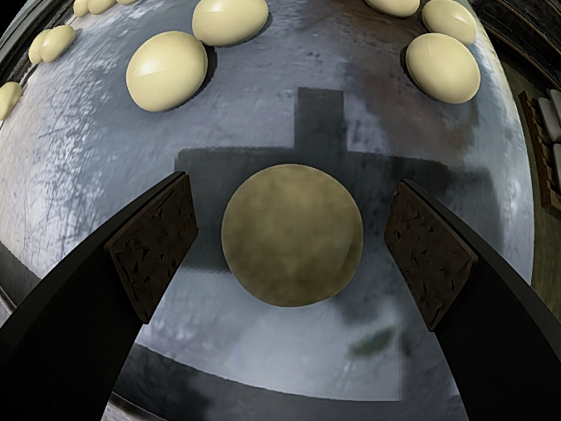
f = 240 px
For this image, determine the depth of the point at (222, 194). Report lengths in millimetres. 119 millimeters
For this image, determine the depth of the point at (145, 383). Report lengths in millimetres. 96 millimeters
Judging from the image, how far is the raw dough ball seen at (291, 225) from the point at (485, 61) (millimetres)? 273 millimeters
